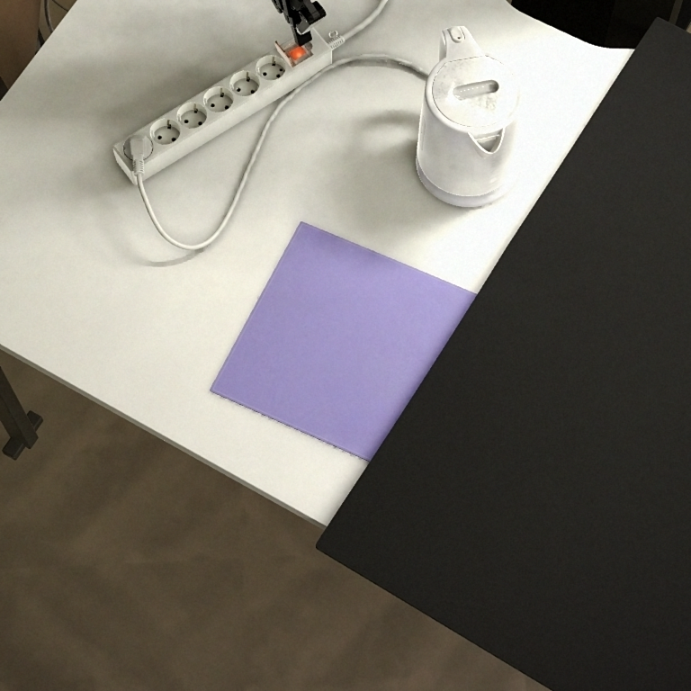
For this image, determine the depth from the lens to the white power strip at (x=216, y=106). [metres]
By my estimate, the white power strip at (x=216, y=106) is 2.13 metres from the camera.
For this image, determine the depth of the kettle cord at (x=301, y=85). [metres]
By my estimate, the kettle cord at (x=301, y=85) is 2.16 metres from the camera.
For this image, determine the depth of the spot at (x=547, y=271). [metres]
By my estimate, the spot at (x=547, y=271) is 2.05 metres from the camera.
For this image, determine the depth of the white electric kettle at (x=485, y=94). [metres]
By my estimate, the white electric kettle at (x=485, y=94) is 1.95 metres from the camera.
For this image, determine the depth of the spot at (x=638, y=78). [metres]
By my estimate, the spot at (x=638, y=78) is 2.16 metres from the camera.
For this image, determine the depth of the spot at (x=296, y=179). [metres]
By my estimate, the spot at (x=296, y=179) is 2.12 metres from the camera.
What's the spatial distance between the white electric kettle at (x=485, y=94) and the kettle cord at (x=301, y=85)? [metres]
A straight line from the white electric kettle at (x=485, y=94) to the kettle cord at (x=301, y=85) would be 0.32 metres long.
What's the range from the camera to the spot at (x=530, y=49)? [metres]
The distance from the camera to the spot at (x=530, y=49) is 2.19 metres.
